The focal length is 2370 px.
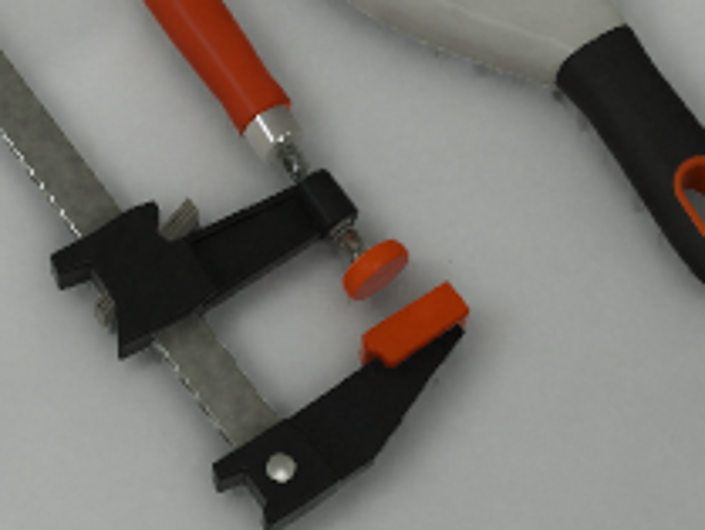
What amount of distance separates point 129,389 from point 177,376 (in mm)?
17

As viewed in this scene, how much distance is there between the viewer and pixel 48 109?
867 millimetres

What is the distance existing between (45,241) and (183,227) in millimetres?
51

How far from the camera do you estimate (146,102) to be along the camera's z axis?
34.31 inches

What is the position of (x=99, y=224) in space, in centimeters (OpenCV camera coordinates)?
(-8.9, -1.4, 83.7)

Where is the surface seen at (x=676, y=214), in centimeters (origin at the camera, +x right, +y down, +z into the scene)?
(11.6, -1.8, 85.0)

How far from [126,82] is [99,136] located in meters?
0.024

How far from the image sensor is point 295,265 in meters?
0.852

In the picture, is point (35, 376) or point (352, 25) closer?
point (35, 376)

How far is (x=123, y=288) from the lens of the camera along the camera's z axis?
82.2cm

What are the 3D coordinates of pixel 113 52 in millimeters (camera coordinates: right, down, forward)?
(-89, -79, 878)

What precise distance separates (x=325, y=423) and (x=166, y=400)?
58 millimetres

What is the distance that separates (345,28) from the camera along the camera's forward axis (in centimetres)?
89.1

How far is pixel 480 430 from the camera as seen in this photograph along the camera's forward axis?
0.834m

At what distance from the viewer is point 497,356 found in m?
0.845

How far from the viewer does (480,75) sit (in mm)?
889

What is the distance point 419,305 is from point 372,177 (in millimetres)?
64

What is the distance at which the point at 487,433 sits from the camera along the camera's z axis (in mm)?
833
